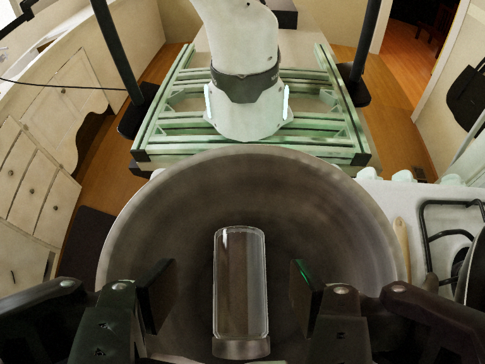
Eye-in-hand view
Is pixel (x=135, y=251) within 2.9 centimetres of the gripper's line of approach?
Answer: No
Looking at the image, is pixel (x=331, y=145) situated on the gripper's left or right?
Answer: Right
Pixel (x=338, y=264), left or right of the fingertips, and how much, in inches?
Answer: 3 inches right
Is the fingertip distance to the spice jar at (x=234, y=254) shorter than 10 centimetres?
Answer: Yes
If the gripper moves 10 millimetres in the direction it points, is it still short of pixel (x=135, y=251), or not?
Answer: Yes
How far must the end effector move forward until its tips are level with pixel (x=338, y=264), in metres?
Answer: About 0.05 metres
